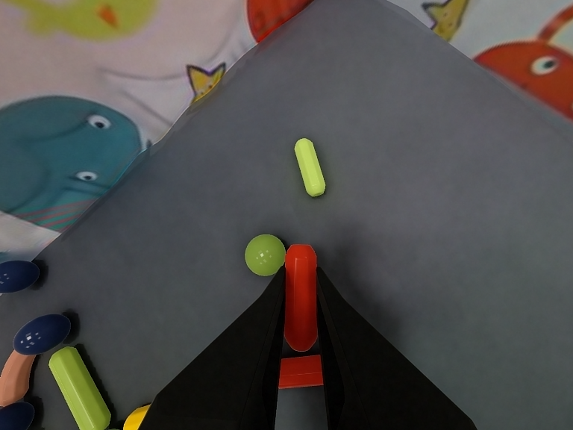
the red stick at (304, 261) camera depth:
9.7 cm
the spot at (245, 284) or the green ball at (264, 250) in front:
the green ball at (264, 250)
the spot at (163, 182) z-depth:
20.8 cm
